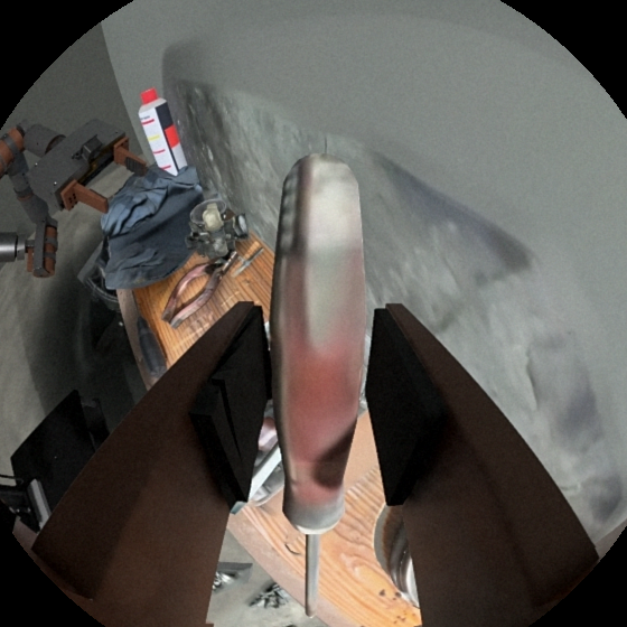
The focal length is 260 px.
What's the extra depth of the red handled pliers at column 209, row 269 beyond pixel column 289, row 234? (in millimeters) about 265 millimetres
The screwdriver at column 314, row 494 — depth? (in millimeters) about 54 millimetres
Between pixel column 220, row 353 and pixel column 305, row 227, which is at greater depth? pixel column 305, row 227
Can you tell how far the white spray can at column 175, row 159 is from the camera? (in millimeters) about 452 millimetres
